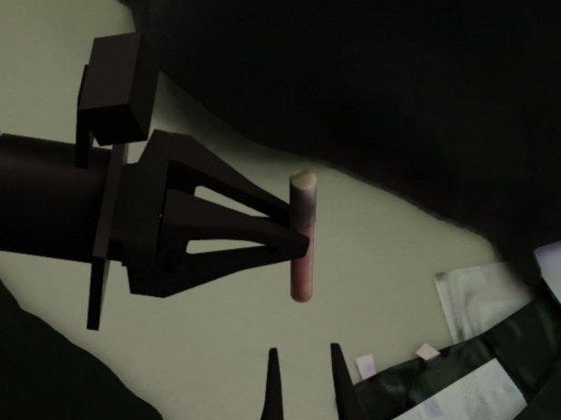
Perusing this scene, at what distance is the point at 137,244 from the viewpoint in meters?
0.54

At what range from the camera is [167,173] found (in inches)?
22.67

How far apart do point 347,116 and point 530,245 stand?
6.57 inches

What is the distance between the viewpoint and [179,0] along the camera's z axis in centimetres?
93.0

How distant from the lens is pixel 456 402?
0.82m

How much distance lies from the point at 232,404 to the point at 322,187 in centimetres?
18.9

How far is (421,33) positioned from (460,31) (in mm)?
37

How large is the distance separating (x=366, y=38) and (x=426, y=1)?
70 millimetres

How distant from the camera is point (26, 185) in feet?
1.81

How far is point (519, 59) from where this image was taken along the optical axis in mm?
931

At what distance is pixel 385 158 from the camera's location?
2.989ft

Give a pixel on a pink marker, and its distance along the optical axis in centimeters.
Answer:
(300, 274), 61.1 centimeters

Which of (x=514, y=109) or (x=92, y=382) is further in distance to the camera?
(x=514, y=109)

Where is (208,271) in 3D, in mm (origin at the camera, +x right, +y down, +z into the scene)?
(-36, 30, 588)

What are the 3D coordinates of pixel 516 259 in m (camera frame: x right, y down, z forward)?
(0.172, 0.036, 0.865)

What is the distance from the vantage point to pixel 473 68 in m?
0.93

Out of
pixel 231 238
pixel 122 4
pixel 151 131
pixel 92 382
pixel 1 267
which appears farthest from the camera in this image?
pixel 122 4

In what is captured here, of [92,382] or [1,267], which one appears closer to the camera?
[92,382]
